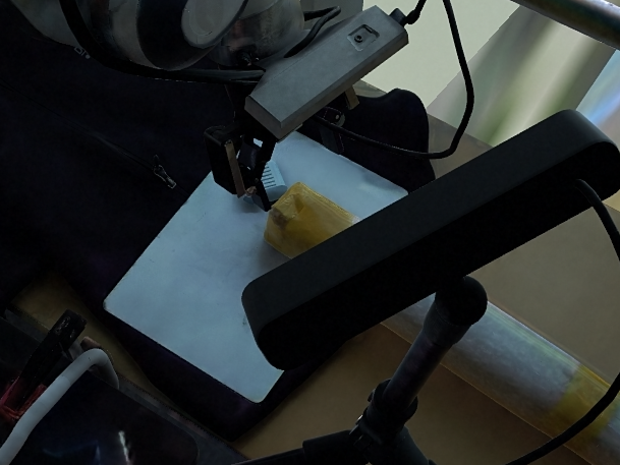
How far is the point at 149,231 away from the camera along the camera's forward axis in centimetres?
121.8

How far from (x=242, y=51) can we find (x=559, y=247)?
1.644 ft

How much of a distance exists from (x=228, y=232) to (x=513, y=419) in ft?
1.15

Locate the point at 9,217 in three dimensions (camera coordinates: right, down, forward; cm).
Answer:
(-32.0, -1.6, 120.8)

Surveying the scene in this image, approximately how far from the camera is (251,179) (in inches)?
39.47

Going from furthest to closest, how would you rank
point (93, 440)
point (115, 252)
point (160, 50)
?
point (115, 252)
point (93, 440)
point (160, 50)

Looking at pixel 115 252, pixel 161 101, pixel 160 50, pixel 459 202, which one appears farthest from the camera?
pixel 161 101

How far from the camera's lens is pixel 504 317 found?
111.4 cm

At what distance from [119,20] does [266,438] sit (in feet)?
1.63

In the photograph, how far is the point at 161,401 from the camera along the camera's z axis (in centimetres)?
114.8

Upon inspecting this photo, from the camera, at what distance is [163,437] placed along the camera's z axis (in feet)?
3.33

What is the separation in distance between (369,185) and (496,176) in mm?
763

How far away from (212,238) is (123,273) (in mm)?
101

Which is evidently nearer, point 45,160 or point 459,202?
point 459,202

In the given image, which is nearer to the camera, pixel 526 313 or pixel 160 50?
pixel 160 50

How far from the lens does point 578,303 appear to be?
1212mm

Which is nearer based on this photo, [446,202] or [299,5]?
[446,202]

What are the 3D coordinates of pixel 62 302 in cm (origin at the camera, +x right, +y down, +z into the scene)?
(-26.2, 7.4, 120.2)

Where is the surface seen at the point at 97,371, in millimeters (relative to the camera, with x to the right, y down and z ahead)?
(-208, 136, 1111)

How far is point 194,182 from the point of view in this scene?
125.6 centimetres

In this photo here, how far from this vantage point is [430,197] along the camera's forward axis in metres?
0.50

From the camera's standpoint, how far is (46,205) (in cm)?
121.5

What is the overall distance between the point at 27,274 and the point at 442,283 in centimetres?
77.5
